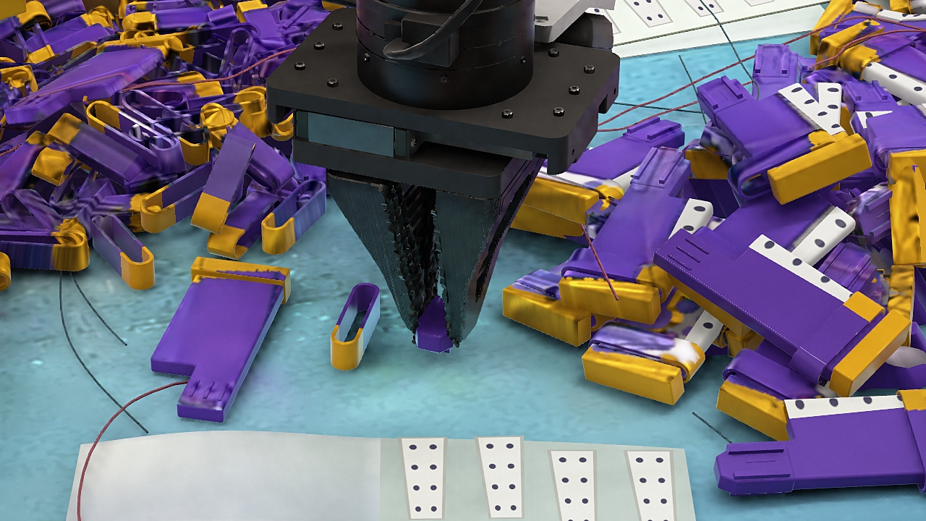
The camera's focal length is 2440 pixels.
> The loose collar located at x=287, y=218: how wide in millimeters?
My estimate is 15 mm.
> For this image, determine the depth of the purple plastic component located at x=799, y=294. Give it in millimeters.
Approximately 822 mm.
